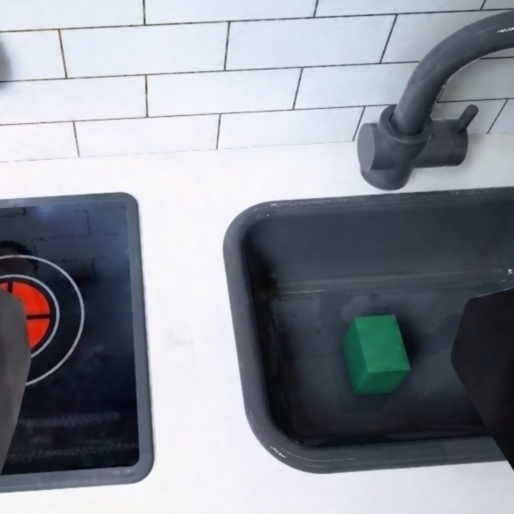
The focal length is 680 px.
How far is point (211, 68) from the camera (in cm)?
42.0
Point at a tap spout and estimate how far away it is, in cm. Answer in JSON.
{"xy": [447, 57], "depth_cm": 37.3}
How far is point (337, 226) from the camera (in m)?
0.462
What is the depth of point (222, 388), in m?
0.387
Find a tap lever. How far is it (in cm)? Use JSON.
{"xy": [460, 156], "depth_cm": 43.9}
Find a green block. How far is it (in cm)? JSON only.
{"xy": [382, 344], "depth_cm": 42.6}
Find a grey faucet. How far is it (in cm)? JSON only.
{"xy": [384, 145], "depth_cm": 43.2}
